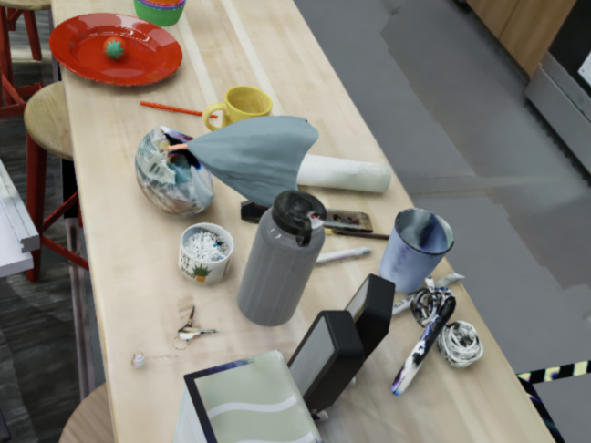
- estimated depth of the white container at 196,260: 36.0 inches.
- the tied bag at 259,175 depth (from camera): 38.2 inches.
- pixel 171,139 distance to camera: 38.8 inches.
- Euclidean the white container at 196,260–the red plate at 76,52: 24.4 inches.
- estimated 3D distance, the tied bag at 259,175 to the grey water bottle at 268,265: 7.3 inches.
- lens-to-pixel 347,413 distance: 33.9 inches.
